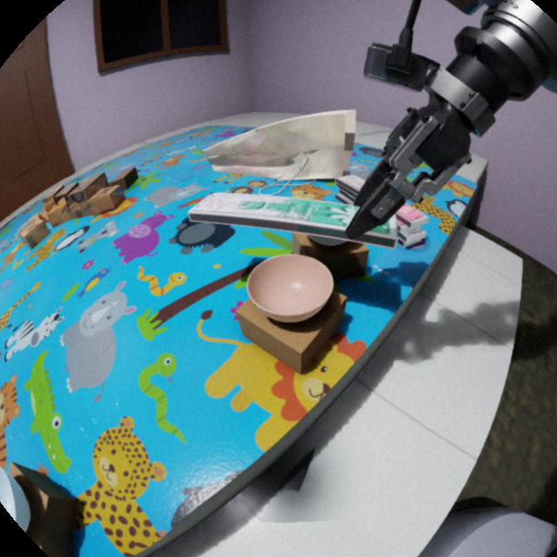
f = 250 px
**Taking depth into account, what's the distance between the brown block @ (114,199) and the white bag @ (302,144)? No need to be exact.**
roughly 54 cm

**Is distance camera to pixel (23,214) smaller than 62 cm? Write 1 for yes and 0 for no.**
0

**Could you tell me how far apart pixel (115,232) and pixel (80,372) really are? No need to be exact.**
roughly 36 cm

